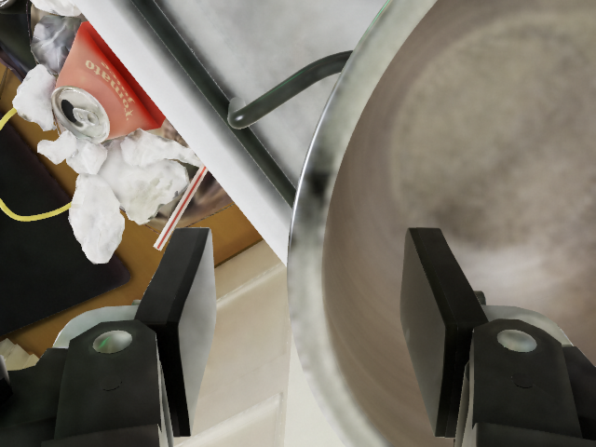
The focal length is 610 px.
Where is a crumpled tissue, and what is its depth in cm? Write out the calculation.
Location: (120, 179)
Edges: (73, 232), (173, 140)
Size in the image = sqrt((173 - 73)^2 + (232 - 140)^2) = 136 px
True size ≈ 11.8 cm
Depth = focal length * true size / size in the image = 610 * 11.8 / 136 = 52.9 cm
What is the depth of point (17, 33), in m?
0.650
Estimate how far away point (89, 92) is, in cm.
46.7
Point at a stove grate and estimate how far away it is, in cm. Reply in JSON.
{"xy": [219, 101], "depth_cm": 24.5}
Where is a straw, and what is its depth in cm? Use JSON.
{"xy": [162, 237], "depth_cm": 52.1}
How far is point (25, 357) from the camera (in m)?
1.493
